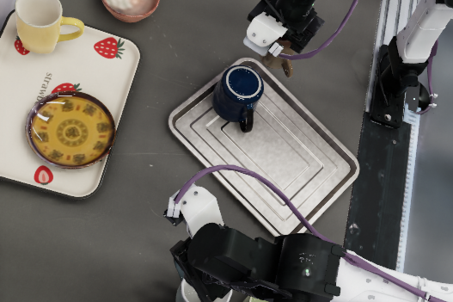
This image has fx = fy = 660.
Prompt: Tell me the width of the dark blue mug at column 240, row 89 in the real world. [m] A rough figure will do. Reply in plain English.
Response: About 0.1 m, judging by the image.

Prompt: Does the yellow brown patterned plate at column 78, row 132 stretch wider than 0.074 m?
Response: yep

Prompt: need distance the dark blue mug at column 240, row 89 to the yellow brown patterned plate at column 78, row 132
[m] A rough figure will do. Reply in plain English.
Response: Around 0.3 m.

